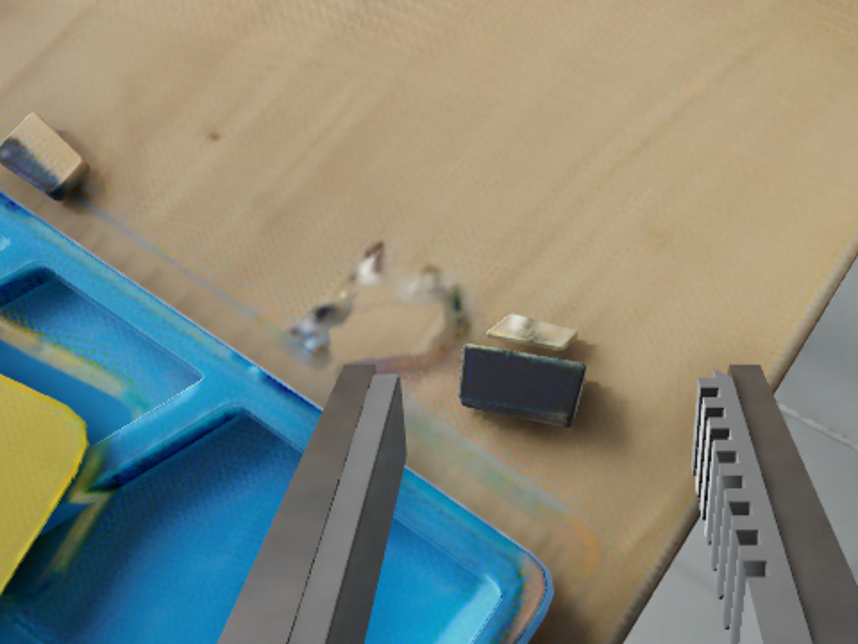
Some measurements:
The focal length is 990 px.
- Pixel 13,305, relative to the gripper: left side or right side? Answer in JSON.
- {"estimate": "left"}
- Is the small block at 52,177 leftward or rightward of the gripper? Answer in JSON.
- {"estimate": "left"}
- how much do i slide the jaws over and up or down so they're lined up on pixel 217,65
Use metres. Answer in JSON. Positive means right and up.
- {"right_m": -0.051, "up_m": 0.027}
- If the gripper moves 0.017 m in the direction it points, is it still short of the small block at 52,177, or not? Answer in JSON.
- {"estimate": true}
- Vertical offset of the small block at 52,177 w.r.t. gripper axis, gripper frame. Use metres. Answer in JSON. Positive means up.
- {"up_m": 0.015}
